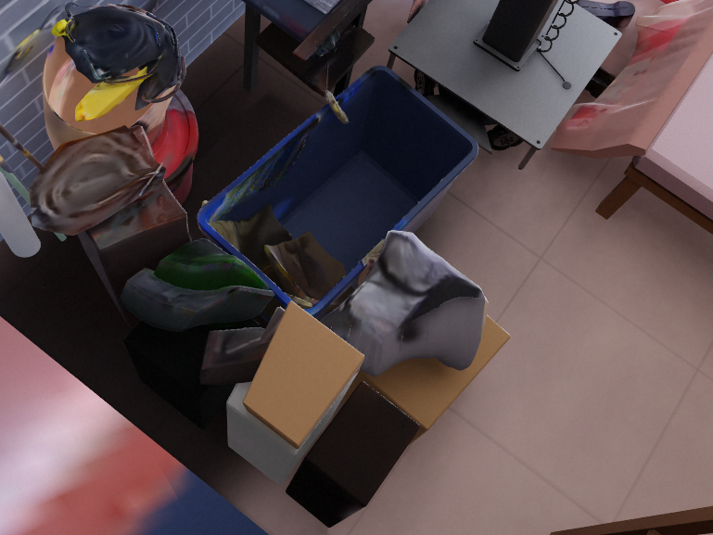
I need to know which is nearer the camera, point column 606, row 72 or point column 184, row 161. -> point column 184, row 161
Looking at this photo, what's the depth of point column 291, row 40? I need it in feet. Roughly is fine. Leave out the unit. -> 8
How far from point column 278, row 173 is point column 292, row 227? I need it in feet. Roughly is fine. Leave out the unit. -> 1
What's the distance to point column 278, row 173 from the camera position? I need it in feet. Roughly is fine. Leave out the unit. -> 7
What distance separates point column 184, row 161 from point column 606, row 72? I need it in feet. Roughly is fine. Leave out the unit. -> 5
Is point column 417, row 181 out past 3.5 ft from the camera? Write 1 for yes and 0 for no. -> 1
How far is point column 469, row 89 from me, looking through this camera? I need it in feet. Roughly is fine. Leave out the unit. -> 8
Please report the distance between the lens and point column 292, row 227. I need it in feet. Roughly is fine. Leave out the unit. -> 8
